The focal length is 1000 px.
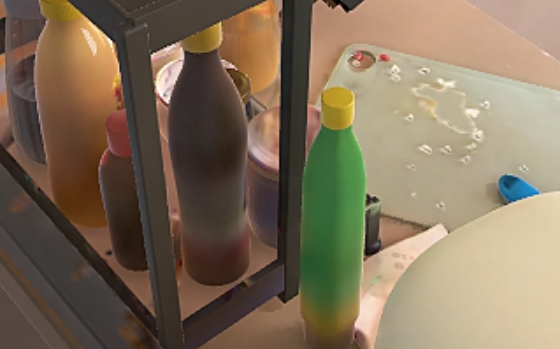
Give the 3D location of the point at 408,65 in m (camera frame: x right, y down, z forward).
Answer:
(0.141, -0.120, 1.089)

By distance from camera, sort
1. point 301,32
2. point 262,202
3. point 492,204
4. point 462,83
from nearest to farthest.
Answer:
point 301,32 → point 262,202 → point 492,204 → point 462,83

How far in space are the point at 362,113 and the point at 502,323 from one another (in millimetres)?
464

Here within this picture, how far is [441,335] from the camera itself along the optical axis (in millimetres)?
607

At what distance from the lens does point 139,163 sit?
2.098 ft

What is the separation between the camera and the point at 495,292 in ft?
2.028

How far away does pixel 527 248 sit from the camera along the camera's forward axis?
64.2 cm

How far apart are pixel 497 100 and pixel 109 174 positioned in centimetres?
45.0

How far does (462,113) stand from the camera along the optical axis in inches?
40.78

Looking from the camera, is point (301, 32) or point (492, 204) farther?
point (492, 204)

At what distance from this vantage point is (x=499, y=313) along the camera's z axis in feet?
1.992

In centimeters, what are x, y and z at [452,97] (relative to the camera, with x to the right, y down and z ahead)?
(18.4, -8.2, 105.3)

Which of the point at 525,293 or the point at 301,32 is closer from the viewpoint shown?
the point at 525,293

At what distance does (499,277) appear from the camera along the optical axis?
626mm

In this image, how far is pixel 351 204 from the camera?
0.704m

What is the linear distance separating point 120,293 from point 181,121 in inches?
7.06

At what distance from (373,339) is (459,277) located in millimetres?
219
